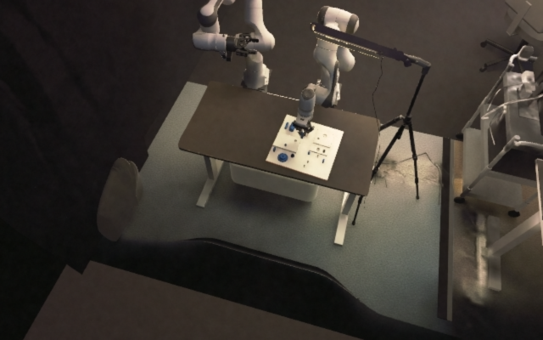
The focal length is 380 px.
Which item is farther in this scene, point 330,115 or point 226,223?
point 226,223

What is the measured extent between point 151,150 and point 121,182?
73.0 centimetres

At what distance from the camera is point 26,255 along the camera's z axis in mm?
2365

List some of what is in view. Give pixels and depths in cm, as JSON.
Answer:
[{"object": "table", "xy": [494, 262], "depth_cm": 280.9}, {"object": "white task board", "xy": [311, 164], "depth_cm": 226.2}, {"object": "light stand", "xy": [333, 32], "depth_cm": 173.2}]

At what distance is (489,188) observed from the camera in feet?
9.862

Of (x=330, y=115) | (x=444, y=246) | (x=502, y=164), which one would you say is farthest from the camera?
(x=444, y=246)

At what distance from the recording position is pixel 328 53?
1937 mm

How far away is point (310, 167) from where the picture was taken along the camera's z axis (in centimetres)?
225.2

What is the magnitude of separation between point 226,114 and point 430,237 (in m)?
1.832

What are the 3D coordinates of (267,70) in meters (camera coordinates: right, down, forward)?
(-0.027, -0.704, 2.675)

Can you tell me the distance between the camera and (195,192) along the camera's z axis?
310.9 cm

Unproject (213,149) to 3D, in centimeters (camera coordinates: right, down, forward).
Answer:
(-35.5, -12.7, 231.4)

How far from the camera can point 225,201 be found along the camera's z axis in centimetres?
307.3

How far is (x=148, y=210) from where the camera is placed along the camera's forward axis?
3.014 meters

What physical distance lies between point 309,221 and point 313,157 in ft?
2.799

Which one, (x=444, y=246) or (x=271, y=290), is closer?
(x=271, y=290)

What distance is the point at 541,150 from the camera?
95.23 inches

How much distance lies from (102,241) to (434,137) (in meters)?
2.963
